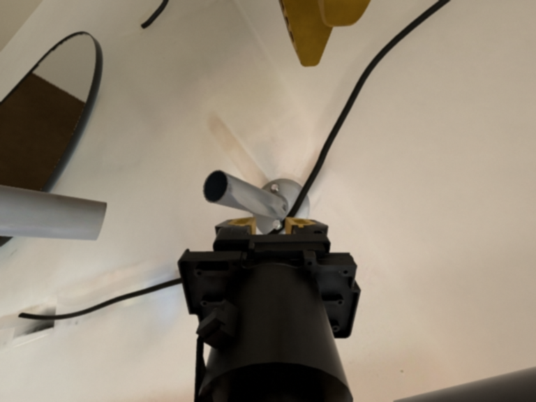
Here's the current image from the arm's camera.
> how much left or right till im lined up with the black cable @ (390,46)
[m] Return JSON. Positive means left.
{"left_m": -0.135}
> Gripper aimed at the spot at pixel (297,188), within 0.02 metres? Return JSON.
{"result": false}
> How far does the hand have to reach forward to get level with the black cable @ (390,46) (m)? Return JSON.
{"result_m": 0.081}
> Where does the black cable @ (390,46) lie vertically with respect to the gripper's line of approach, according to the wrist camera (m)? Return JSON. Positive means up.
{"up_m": 0.181}
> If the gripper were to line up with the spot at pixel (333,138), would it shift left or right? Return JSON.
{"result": "right"}
